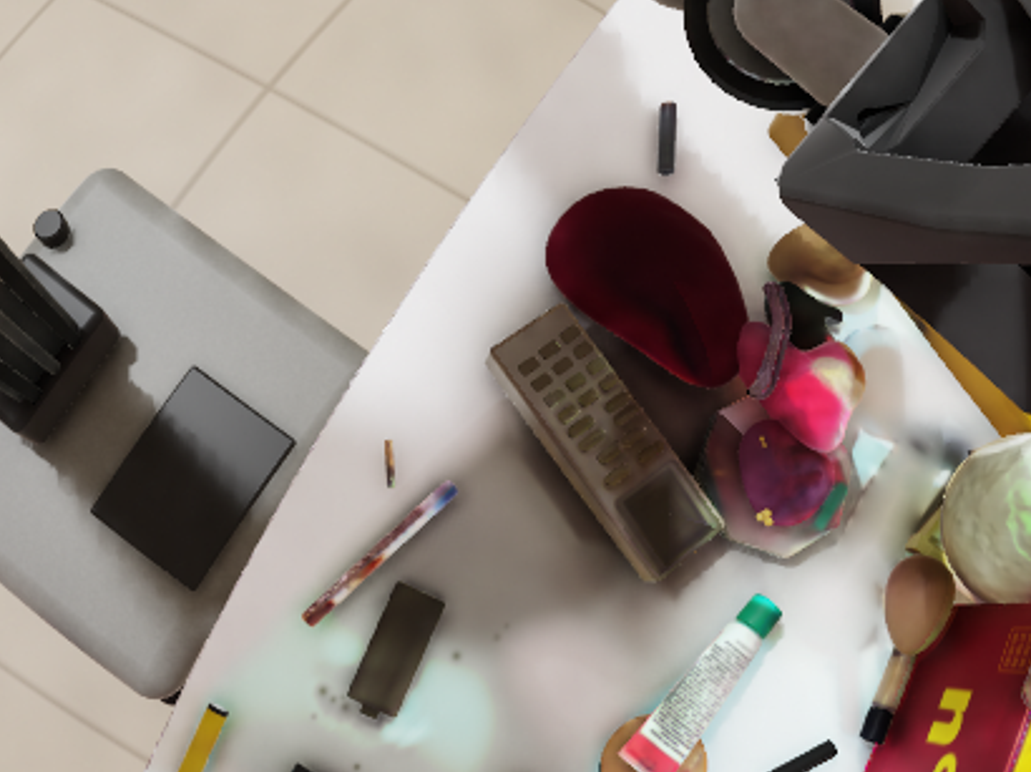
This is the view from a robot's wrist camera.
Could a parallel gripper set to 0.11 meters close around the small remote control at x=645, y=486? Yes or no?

Yes

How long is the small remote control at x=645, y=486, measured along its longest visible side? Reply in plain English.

The length of the small remote control at x=645, y=486 is about 0.13 meters.

